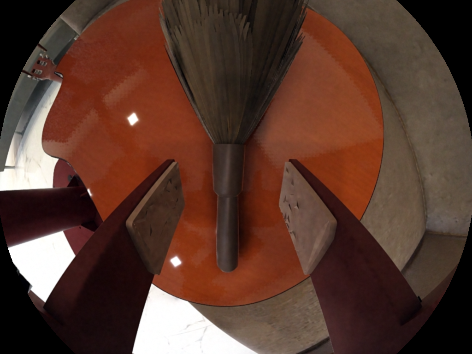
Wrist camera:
Query: is the spot at pixel <309, 165> on the gripper's right side
A. Yes
B. No
Result: A
Query: How far are the tips of the gripper jaws from the feather duster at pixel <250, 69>?
A. 2.0 inches
B. 1.0 inches
C. 4.2 inches
Result: A
Query: Can you tell how far the spot at pixel <309, 165> is from the camera?
A. 12.7 inches
B. 21.3 inches
C. 4.5 inches
D. 7.5 inches
Result: C
